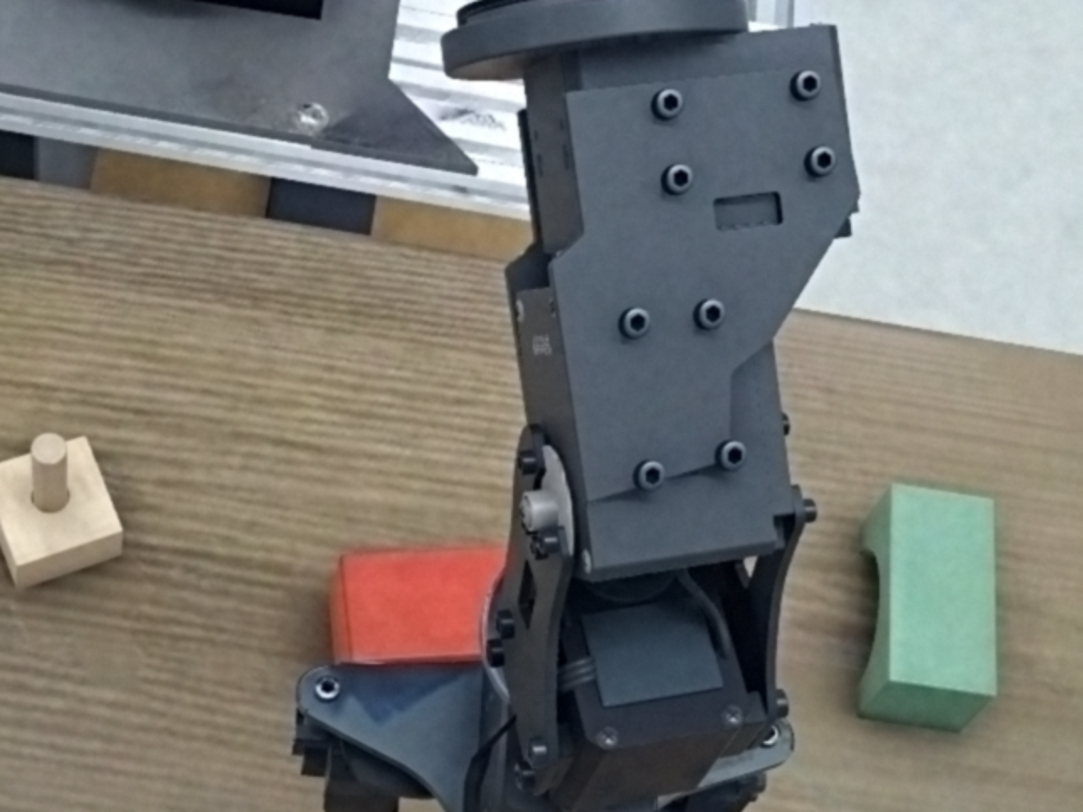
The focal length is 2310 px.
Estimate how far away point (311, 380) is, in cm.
66.0
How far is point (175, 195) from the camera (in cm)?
132.1
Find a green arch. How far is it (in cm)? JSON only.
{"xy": [949, 550], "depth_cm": 63.4}
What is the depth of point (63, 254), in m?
0.67
